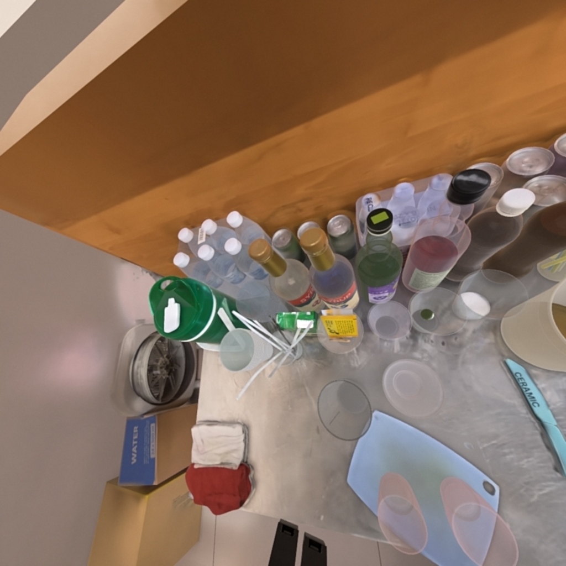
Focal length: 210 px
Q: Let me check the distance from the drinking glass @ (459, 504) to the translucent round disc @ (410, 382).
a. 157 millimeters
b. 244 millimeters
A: a.
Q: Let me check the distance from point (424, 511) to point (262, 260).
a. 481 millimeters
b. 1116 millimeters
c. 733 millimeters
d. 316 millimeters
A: a.
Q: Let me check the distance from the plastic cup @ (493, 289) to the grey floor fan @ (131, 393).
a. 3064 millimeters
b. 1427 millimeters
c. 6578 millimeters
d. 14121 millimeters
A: b.
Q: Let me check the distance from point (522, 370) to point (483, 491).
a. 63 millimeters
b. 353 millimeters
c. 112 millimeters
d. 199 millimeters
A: d.
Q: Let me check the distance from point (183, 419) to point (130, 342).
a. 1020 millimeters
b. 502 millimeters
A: b.
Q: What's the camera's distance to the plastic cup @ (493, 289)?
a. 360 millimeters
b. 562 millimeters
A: a.
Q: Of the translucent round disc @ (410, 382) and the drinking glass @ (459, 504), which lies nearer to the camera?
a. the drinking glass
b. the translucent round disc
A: a.
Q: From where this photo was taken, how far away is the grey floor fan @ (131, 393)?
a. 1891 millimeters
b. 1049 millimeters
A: b.
